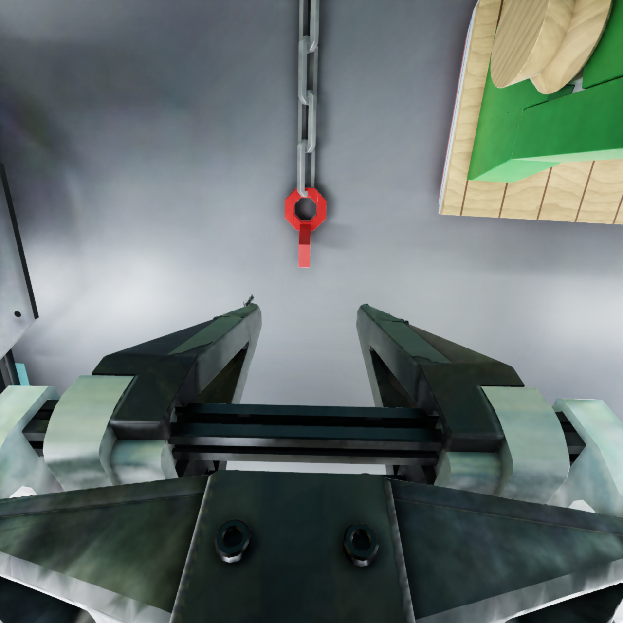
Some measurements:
Q: From pixel <422, 11>, how far is the chain at pixel <308, 46> in cm?
A: About 6.5 centimetres.
Q: If you measured from the camera, would pixel <382, 374> or the chain at pixel <308, 46> be closer?
A: Pixel <382, 374>.
Q: Quick one: depth of pixel <221, 382> in cm?
A: About 13.3 centimetres.
Q: Of pixel <544, 154> and pixel <108, 318>, is the latter farther from the camera? Write 1 for yes and 0 for no.
A: 1
Q: How far from the camera would you say pixel <250, 251> is in cm?
A: About 23.7 centimetres.
Q: i need the depth for pixel <99, 321>
(Unit: cm)
A: About 25.5 centimetres.
Q: Are the camera and pixel <422, 11> more than 27 centimetres apart? Write 1 for yes and 0 for no.
A: 0
